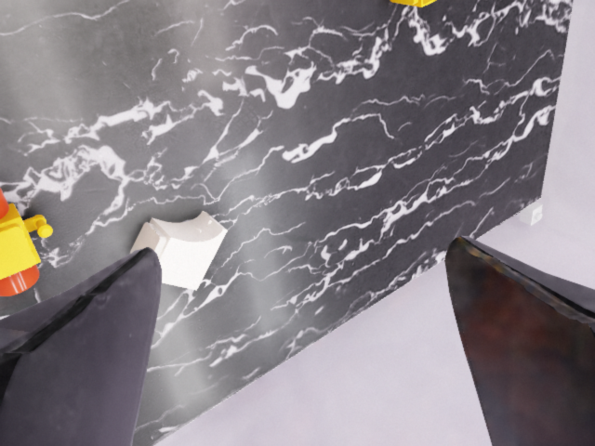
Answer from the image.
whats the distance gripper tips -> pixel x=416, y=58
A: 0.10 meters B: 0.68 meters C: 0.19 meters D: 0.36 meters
D
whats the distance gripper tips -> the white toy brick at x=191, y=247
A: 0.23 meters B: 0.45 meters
A
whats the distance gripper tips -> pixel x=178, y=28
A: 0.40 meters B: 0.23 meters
B
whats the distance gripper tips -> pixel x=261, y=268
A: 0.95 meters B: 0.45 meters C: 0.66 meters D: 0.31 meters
D
